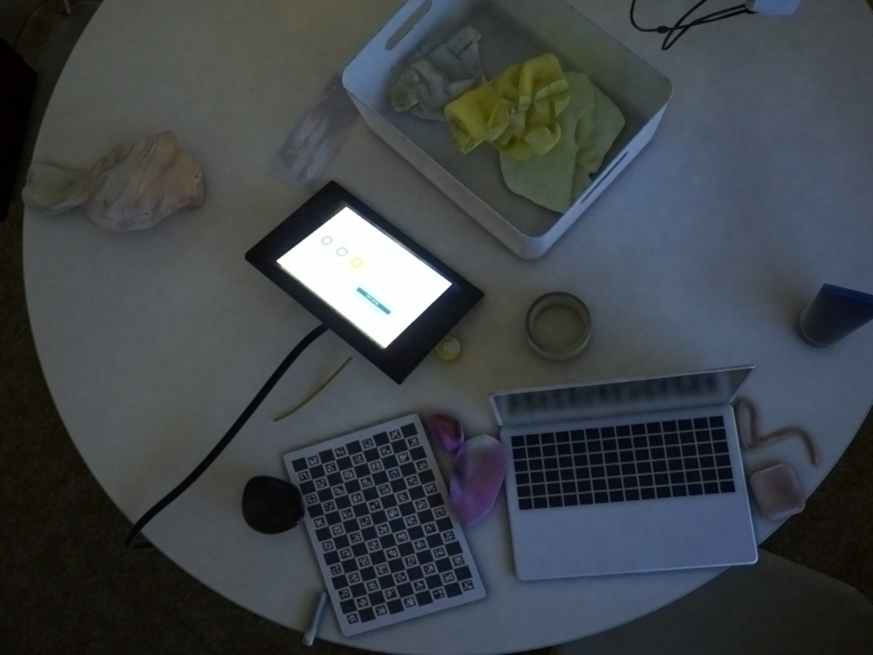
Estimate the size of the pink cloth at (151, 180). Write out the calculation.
Real size ≈ 18.5 cm
Edges: (86, 200), (199, 167)
Apparent size = √((199 − 86)² + (200 − 167)²) = 118 px
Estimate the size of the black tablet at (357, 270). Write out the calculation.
Real size ≈ 30.3 cm
Edges: (289, 215), (442, 340)
Apparent size = √((442 − 289)² + (340 − 215)²) = 198 px
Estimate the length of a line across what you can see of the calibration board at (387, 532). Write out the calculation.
Real size ≈ 27.6 cm
Edges: (353, 432), (416, 617)
Apparent size = √((416 − 353)² + (617 − 432)²) = 195 px
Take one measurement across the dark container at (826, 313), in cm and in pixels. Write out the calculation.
Real size ≈ 7.7 cm
Edges: (805, 309), (865, 323)
Apparent size = √((865 − 805)² + (323 − 309)²) = 62 px
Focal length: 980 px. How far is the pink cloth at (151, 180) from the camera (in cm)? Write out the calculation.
Distance from the camera = focal length × real size ÷ apparent size = 980 × 18.5 ÷ 118 = 153.6 cm
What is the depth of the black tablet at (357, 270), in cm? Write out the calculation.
Distance from the camera = focal length × real size ÷ apparent size = 980 × 30.3 ÷ 198 = 150.0 cm
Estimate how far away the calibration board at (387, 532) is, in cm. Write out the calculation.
Distance from the camera = focal length × real size ÷ apparent size = 980 × 27.6 ÷ 195 = 138.7 cm
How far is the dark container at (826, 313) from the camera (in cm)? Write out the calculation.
Distance from the camera = focal length × real size ÷ apparent size = 980 × 7.7 ÷ 62 = 121.7 cm
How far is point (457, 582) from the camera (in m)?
1.384
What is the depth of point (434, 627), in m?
1.385
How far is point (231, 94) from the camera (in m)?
1.626
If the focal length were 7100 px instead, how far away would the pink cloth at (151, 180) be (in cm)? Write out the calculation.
Distance from the camera = focal length × real size ÷ apparent size = 7100 × 18.5 ÷ 118 = 1113.1 cm
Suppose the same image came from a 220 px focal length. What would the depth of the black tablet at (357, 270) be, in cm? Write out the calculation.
Distance from the camera = focal length × real size ÷ apparent size = 220 × 30.3 ÷ 198 = 33.7 cm
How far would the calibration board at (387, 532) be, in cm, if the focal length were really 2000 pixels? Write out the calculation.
Distance from the camera = focal length × real size ÷ apparent size = 2000 × 27.6 ÷ 195 = 283.1 cm
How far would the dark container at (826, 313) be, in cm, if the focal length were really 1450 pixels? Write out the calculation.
Distance from the camera = focal length × real size ÷ apparent size = 1450 × 7.7 ÷ 62 = 180.1 cm
